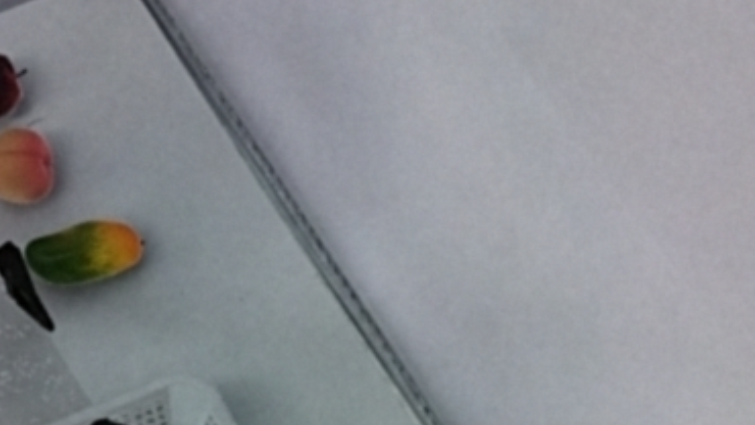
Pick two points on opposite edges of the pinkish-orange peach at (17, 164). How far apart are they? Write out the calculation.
Real size ≈ 7.7 cm
Edge pixels: (17, 128), (17, 201)
Size in pixels = 201 − 128 = 73 px
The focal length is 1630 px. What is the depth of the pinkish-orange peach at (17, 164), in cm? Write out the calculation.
Distance from the camera = focal length × real size ÷ size in pixels = 1630 × 7.7 ÷ 73 = 171.9 cm
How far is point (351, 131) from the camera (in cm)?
160.0
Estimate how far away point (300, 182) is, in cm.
179.6
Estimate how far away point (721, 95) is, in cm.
103.4
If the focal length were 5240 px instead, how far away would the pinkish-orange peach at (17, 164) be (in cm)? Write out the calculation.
Distance from the camera = focal length × real size ÷ size in pixels = 5240 × 7.7 ÷ 73 = 552.7 cm
